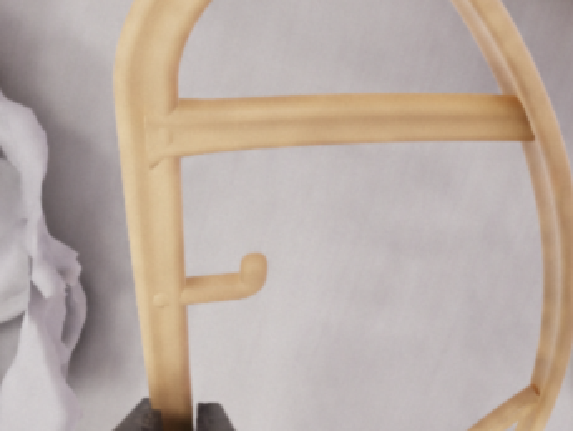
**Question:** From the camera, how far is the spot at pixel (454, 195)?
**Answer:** It's roughly 296 millimetres from the lens.

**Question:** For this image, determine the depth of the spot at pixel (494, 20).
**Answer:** I'd say 72 millimetres.

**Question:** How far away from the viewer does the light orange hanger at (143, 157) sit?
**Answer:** Estimated at 85 millimetres.

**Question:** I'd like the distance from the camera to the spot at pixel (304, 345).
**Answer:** Roughly 311 millimetres.

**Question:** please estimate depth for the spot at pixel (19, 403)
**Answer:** Its depth is about 240 millimetres.

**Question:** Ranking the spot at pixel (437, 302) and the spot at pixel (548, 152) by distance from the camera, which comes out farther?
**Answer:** Looks like the spot at pixel (437, 302).

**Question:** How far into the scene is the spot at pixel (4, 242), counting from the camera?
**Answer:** I'd estimate 242 millimetres.

